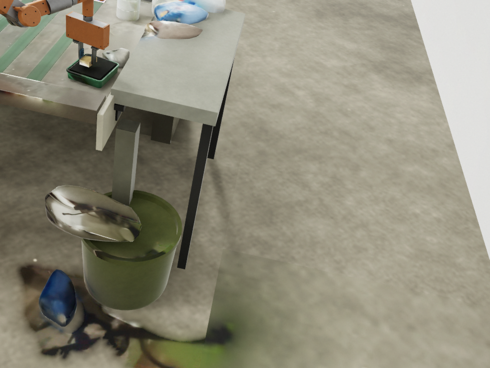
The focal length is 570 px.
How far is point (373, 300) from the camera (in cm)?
284.9
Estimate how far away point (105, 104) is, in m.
2.127
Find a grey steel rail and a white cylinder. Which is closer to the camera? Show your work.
Grey steel rail: at (33, 93), depth ≈ 207.2 cm
White cylinder: at (121, 13), depth ≈ 265.7 cm
Compare the depths: 207.2 < 265.7
Closer to the camera: grey steel rail
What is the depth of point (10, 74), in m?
2.161
